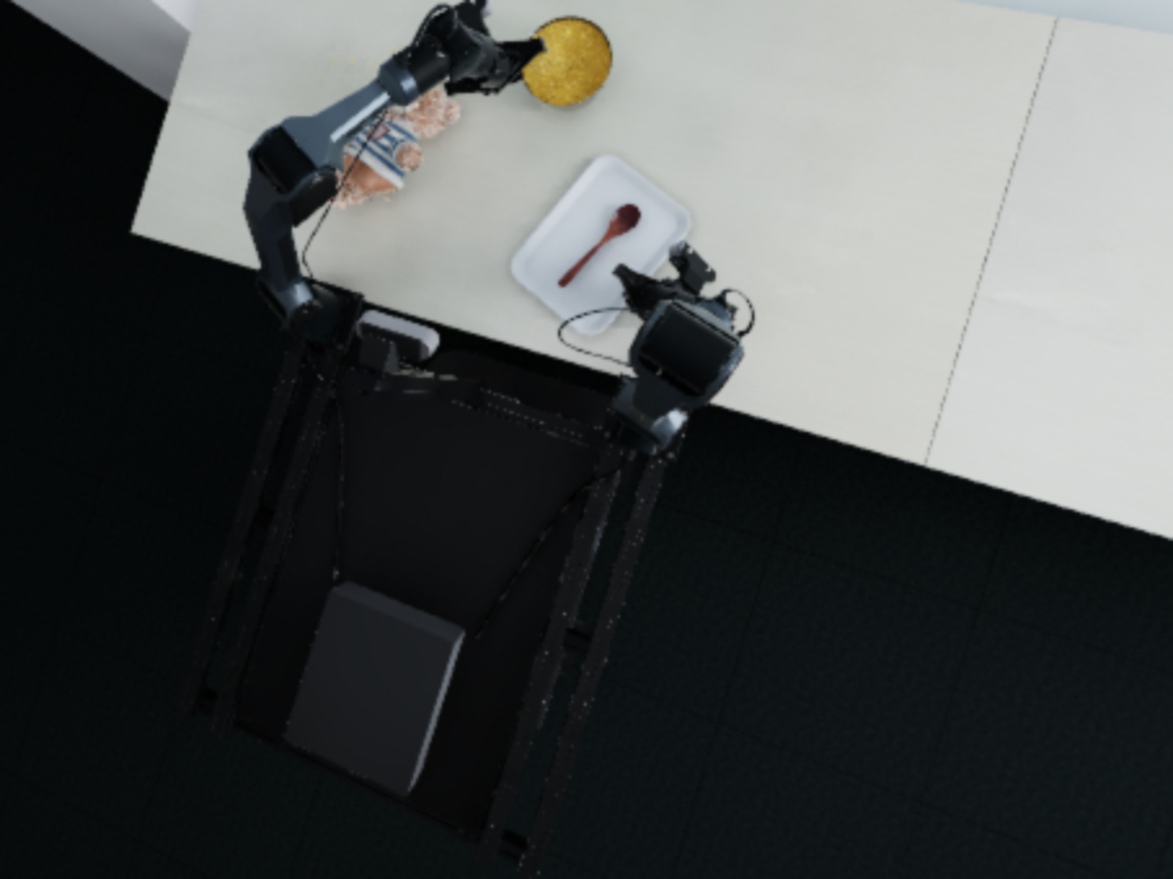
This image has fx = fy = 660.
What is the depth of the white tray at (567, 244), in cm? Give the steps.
Actual span ≈ 26.8 cm
Opposite edges: (547, 307), (650, 183)
Span in the image = √((650 - 547)² + (307 - 183)²) = 161 px
Depth = focal length × actual span / span in the image = 660 × 26.8 / 161 = 109.9 cm
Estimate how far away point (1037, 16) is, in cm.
100.5
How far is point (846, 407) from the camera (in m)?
1.023
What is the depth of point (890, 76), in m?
1.041
